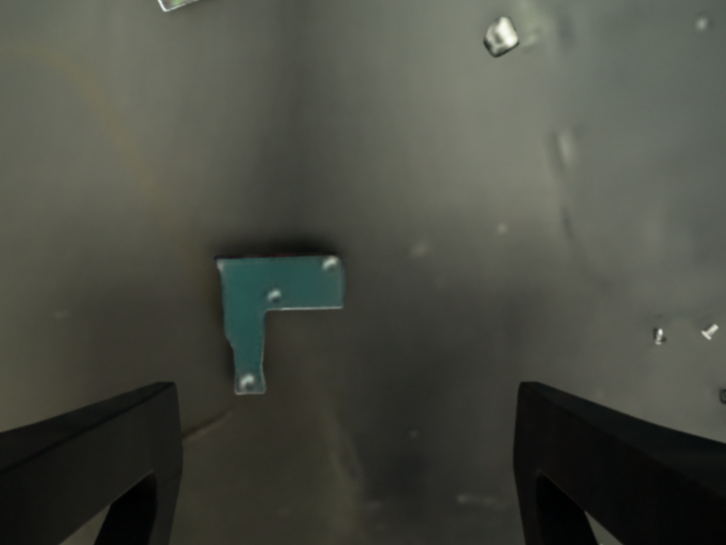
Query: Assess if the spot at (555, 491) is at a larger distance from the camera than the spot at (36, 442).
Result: Yes.
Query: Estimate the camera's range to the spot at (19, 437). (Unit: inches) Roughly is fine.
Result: 3 inches, roughly.
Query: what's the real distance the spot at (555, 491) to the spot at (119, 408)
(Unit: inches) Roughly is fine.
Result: Somewhere around 2 inches.
